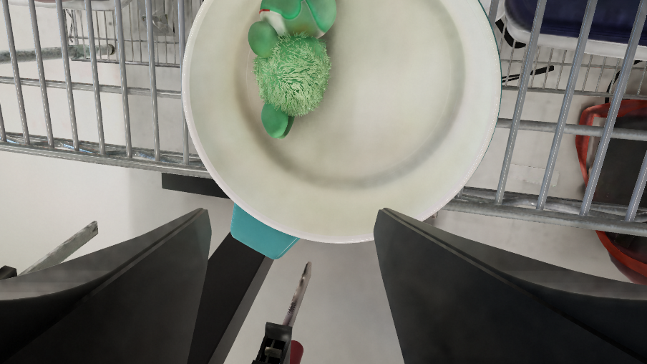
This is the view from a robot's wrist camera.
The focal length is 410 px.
**Question:** How big is the gap between the gripper tips and the green toy located at column 295, row 6? Roughly is fine. Use a full sentence.
**Answer:** The green toy located at column 295, row 6 sits 0.10 m from the gripper's fingertips.

**Question:** How close are the fingertips to pixel column 113, row 89, distance-wise? Roughly is fine. Use a full sentence.
**Answer:** Right now, pixel column 113, row 89 is 0.18 m from the gripper tips.

**Question:** What's the horizontal offset of pixel column 476, row 93 from the tool tip in this view? Roughly is fine. Use a full sentence.
**Answer:** Seen from the wrist camera, pixel column 476, row 93 is offset from the fingertips by 0.08 m right.

